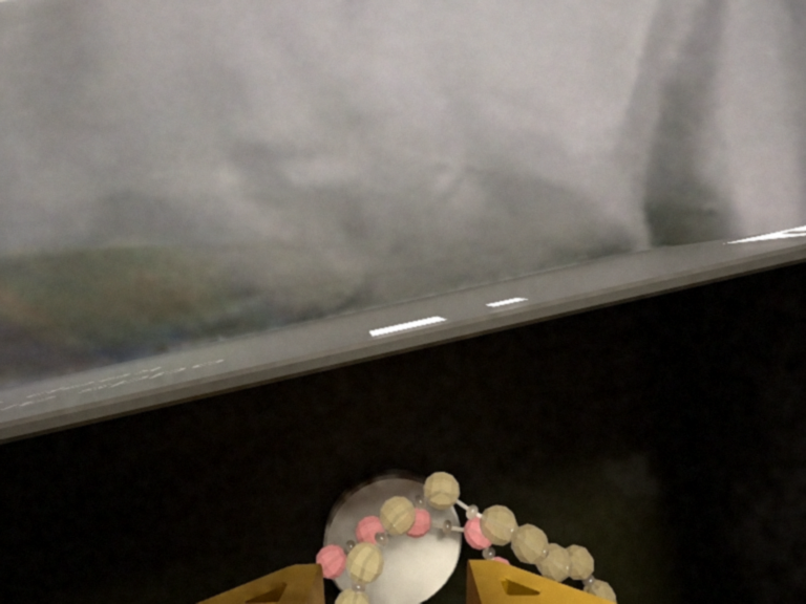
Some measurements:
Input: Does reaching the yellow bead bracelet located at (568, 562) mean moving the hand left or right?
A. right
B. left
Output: A
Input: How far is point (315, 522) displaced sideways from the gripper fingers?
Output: 1.9 centimetres to the left
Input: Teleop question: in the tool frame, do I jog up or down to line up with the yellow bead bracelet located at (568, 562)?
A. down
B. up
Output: A
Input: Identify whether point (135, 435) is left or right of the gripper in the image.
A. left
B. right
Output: A
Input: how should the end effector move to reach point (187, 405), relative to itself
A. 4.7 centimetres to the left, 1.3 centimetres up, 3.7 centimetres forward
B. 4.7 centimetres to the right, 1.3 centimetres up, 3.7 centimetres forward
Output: A
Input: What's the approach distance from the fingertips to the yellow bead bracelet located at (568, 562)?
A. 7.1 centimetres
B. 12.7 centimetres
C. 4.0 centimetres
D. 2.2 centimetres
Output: D
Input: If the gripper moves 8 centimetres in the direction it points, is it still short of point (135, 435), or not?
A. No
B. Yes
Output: A
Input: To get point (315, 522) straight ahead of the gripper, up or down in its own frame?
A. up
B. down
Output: B
